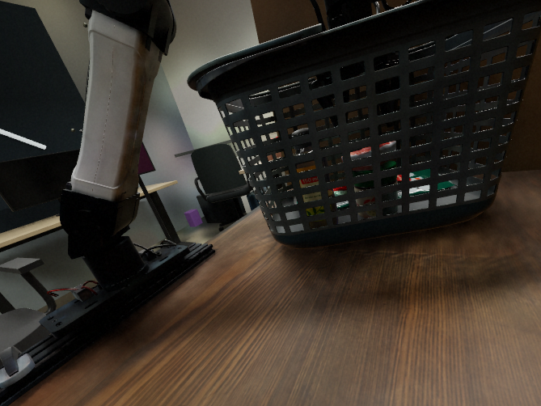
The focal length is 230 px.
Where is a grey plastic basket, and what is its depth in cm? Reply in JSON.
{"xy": [475, 27], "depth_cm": 22.7}
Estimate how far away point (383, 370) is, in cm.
18.5
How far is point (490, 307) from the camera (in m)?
0.213
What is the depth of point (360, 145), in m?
0.285
